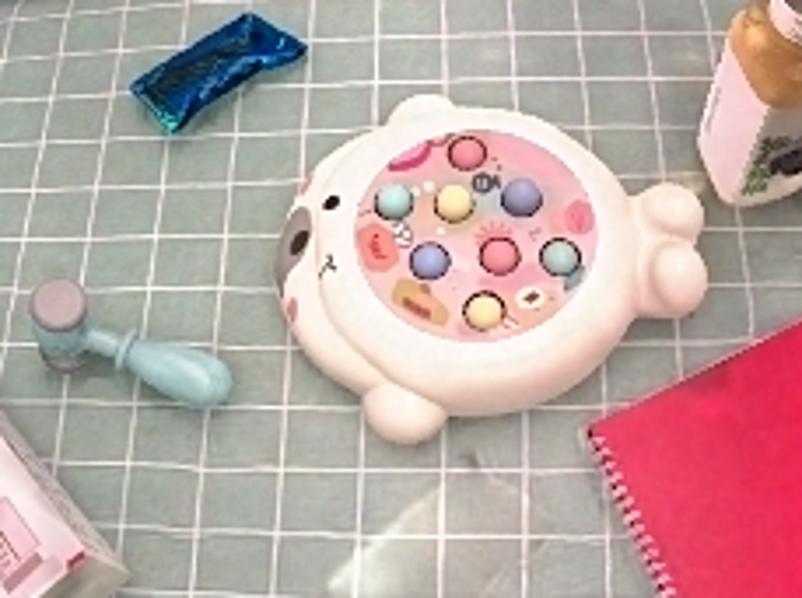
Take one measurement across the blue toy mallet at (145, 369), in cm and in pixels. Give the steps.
True size: about 12.3 cm
Edge pixels: (28, 305), (211, 405)
Size in pixels = sqrt((211 - 28)^2 + (405 - 305)^2) = 209 px
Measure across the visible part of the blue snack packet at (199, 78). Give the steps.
True size: about 10.9 cm
Edge pixels: (151, 108), (279, 30)
Size in pixels = sqrt((279 - 151)^2 + (108 - 30)^2) = 150 px
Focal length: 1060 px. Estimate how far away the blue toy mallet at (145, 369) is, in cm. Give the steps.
Depth = focal length * true size / size in pixels = 1060 * 12.3 / 209 = 62.4 cm
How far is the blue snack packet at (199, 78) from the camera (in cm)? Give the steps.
Depth = focal length * true size / size in pixels = 1060 * 10.9 / 150 = 77.0 cm
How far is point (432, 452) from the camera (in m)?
0.603
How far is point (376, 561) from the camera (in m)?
0.581
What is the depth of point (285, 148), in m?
0.712
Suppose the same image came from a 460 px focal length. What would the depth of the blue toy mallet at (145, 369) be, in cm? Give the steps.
Depth = focal length * true size / size in pixels = 460 * 12.3 / 209 = 27.1 cm
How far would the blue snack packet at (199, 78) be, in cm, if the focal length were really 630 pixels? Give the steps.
Depth = focal length * true size / size in pixels = 630 * 10.9 / 150 = 45.8 cm
